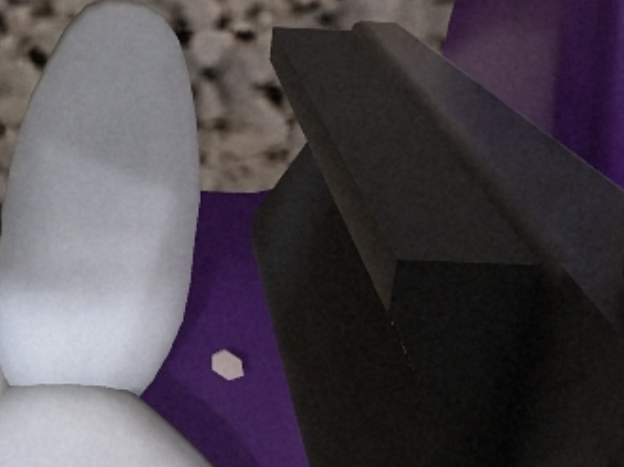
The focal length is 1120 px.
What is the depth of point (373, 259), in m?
0.062
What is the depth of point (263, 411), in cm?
13.8
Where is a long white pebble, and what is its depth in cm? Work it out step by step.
Position in the image: (99, 101)
Endpoints: (71, 383), (138, 2)
Apparent size = sqrt((138 - 71)^2 + (383 - 2)^2) = 387 px
Real size: about 4.2 cm
Depth = focal length * real size / apparent size = 1120 * 4.2 / 387 = 12.2 cm
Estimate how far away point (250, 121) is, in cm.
12.4
